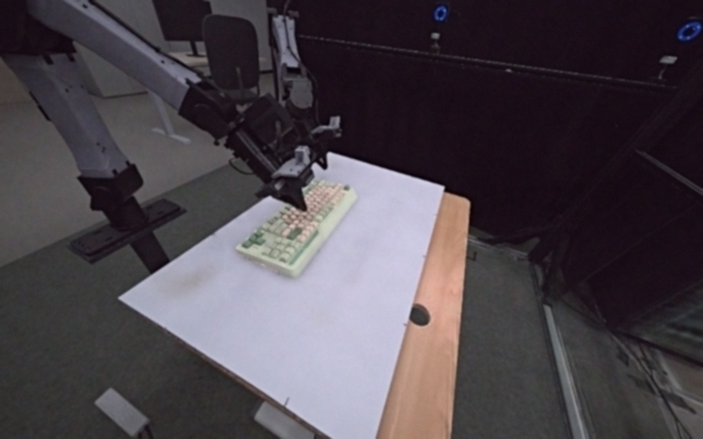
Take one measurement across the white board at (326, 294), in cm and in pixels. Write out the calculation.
Actual size ≈ 50.2 cm
Endpoints: (185, 252), (408, 319)
Size in pixels = √((408 - 185)² + (319 - 252)²) = 233 px
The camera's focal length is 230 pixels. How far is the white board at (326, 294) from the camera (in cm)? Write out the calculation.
Distance from the camera = focal length · actual size / size in pixels = 230 · 50.2 / 233 = 49.6 cm
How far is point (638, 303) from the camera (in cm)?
112.5
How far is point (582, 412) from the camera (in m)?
0.949
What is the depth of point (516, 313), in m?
1.281
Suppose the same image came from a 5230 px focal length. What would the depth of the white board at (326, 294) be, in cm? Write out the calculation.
Distance from the camera = focal length · actual size / size in pixels = 5230 · 50.2 / 233 = 1126.8 cm
